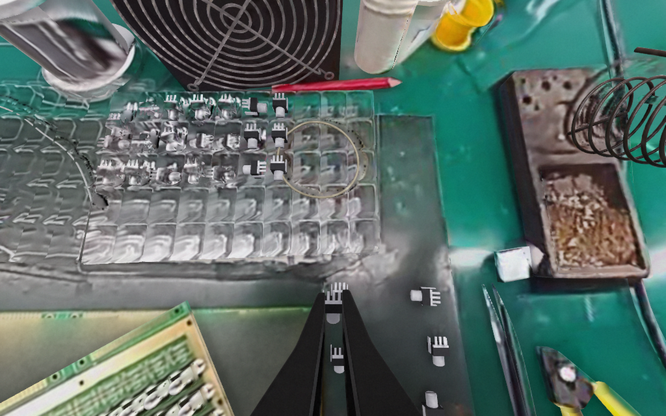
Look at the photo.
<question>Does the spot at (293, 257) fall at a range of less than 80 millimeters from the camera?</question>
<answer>No.</answer>
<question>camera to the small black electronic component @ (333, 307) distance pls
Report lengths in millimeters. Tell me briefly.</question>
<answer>113 millimeters.</answer>
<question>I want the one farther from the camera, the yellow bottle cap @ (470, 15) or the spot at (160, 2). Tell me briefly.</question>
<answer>Looks like the yellow bottle cap @ (470, 15).</answer>
